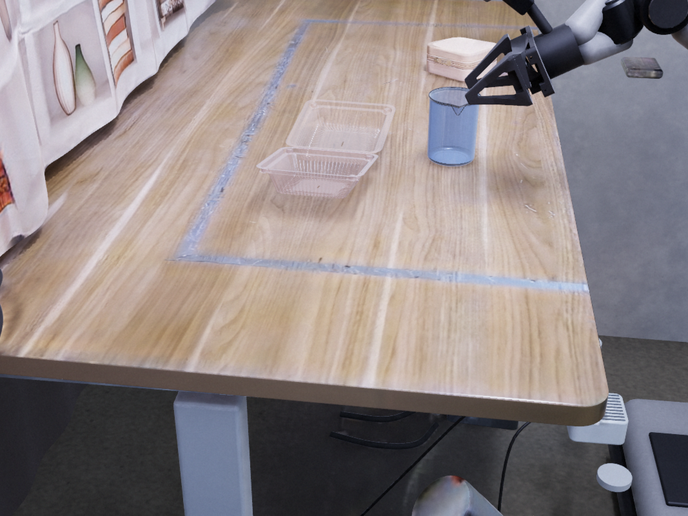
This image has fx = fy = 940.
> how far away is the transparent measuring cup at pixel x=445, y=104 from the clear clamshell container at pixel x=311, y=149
Roughly 0.19 m.
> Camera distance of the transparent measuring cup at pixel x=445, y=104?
About 1.28 m from the camera.
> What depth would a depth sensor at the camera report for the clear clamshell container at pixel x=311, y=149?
About 1.30 m from the camera.
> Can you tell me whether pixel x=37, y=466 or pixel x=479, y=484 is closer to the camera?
It's pixel x=37, y=466.
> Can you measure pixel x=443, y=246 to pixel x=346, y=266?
approx 0.13 m
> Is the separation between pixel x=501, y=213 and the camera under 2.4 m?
Yes.
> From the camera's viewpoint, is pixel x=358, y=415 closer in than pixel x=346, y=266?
No.
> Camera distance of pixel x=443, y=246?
1.12 m from the camera.
